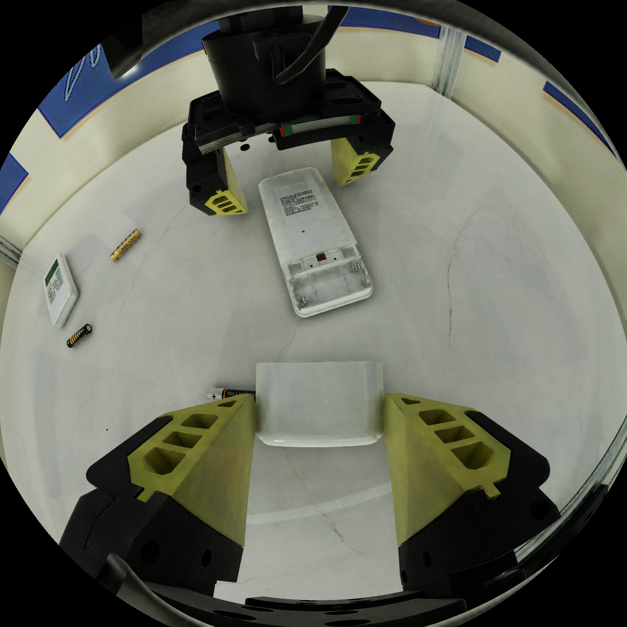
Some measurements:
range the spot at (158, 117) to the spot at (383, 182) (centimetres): 44.1
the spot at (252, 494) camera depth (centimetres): 11.9
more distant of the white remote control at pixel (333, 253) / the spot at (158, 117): spot at (158, 117)
